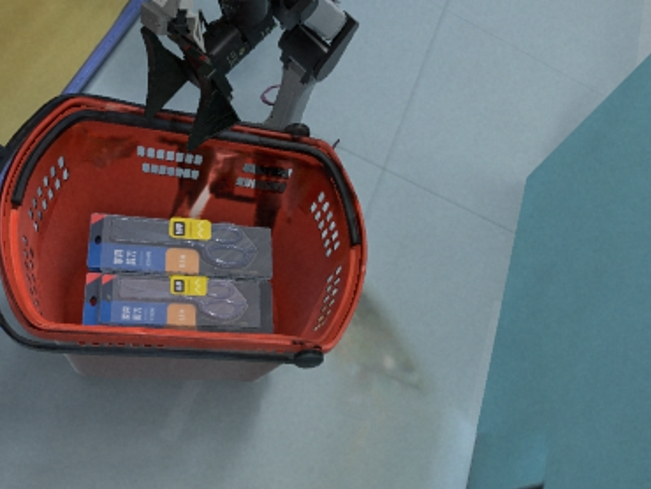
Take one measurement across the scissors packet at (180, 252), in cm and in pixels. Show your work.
True size ≈ 9.4 cm
Edge pixels: (179, 272), (182, 218)
Size in pixels = √((182 - 179)² + (272 - 218)²) = 54 px
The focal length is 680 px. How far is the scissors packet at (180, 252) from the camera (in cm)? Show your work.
Depth = focal length × true size / size in pixels = 680 × 9.4 / 54 = 118.4 cm
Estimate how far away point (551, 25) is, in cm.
211.0
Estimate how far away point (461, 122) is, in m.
1.78
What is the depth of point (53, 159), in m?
0.97
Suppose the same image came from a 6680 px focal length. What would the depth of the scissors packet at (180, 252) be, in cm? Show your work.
Depth = focal length × true size / size in pixels = 6680 × 9.4 / 54 = 1162.8 cm
